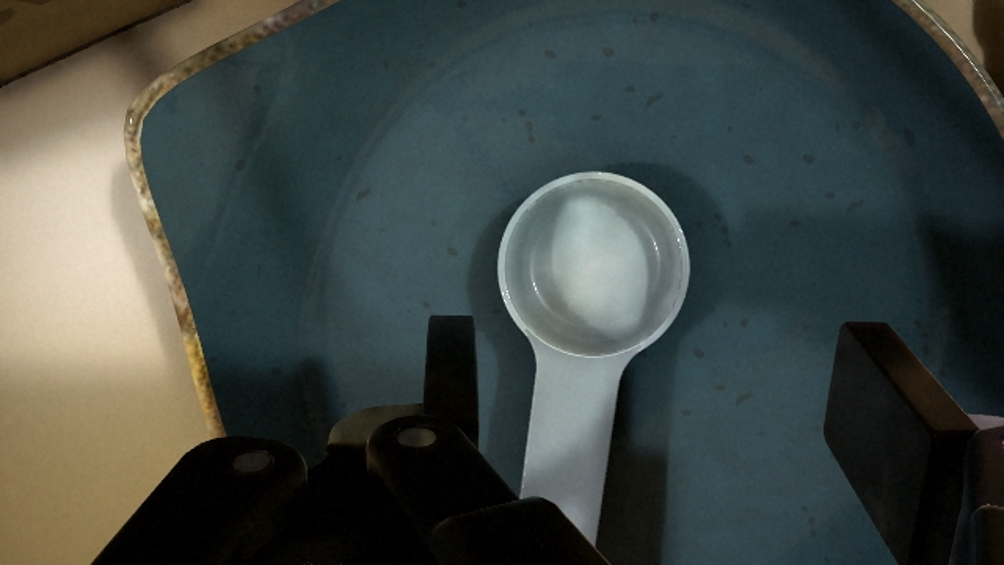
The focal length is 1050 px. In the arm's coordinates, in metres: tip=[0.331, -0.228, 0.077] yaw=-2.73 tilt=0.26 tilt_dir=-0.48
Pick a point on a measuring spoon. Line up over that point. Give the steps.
Measuring spoon: pixel (587, 297)
Spot straight below the gripper: (648, 291)
Offset right in the picture: about -0.014 m
Offset up in the picture: about -0.003 m
Picture right, in the arm's axes = (cos(yaw), sin(yaw)) = (cos(-2.73), sin(-2.73)) = (-0.916, -0.400)
Picture up, in the arm's axes = (-sin(yaw), cos(yaw)) = (0.400, -0.916)
Move = offset right * picture right + offset up * picture up = -0.014 * (-0.916, -0.400) + (-0.003) * (0.400, -0.916) = (0.012, 0.008) m
Goal = tip + move = (0.331, -0.228) + (0.012, 0.008) = (0.343, -0.220) m
Length of the move = sqrt(0.012^2 + 0.008^2) = 0.014 m
Lined up already (within 0.02 m)? 0.014 < 0.02, so yes
